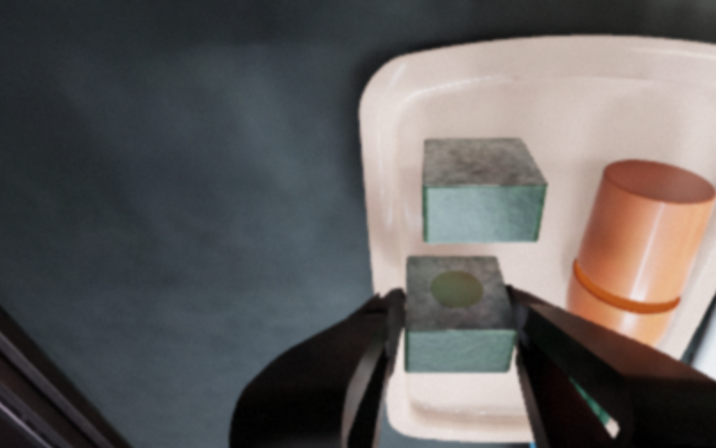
Prompt: Of the two, the sushi slice at pixel x=453, y=310 and the spot at x=135, y=287, which one is farther back?
Response: spot at x=135, y=287

Prompt: Quick one: depth of the spot at x=240, y=285? (in cm) Number only.
Response: 19.6

Prompt: what is distance of the spot at x=459, y=70 to the camera
(in cm) Number only.
Response: 10.6

Prompt: What's the distance to the spot at x=532, y=49 from the camera position? (in cm) Number only.
Response: 9.8

Prompt: How much distance separates the camera from the spot at x=647, y=257? (in cm) Number only.
Response: 10.1

Prompt: Seen from the camera, which is farther off, the spot at x=421, y=341 or the spot at x=176, y=131?
Response: spot at x=176, y=131

